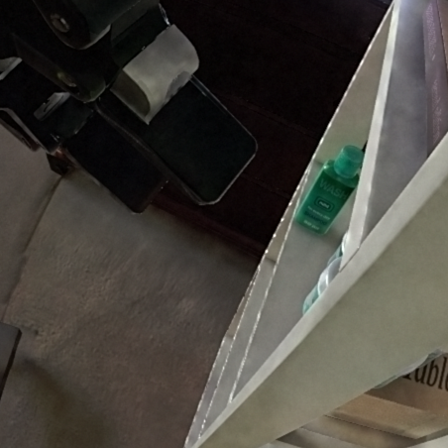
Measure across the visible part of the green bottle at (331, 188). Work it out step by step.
Physical size ≈ 3.5 cm
Opposite edges: (316, 179), (349, 198)
Size in pixels = √((349 - 316)² + (198 - 179)²) = 38 px
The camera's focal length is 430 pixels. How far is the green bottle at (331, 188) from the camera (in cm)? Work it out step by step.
Depth = focal length · physical size / size in pixels = 430 · 3.5 / 38 = 39.6 cm
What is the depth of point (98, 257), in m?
1.006
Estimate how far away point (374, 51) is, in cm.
36.2
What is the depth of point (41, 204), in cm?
103.6
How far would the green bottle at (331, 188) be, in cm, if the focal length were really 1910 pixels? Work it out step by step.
Depth = focal length · physical size / size in pixels = 1910 · 3.5 / 38 = 175.9 cm
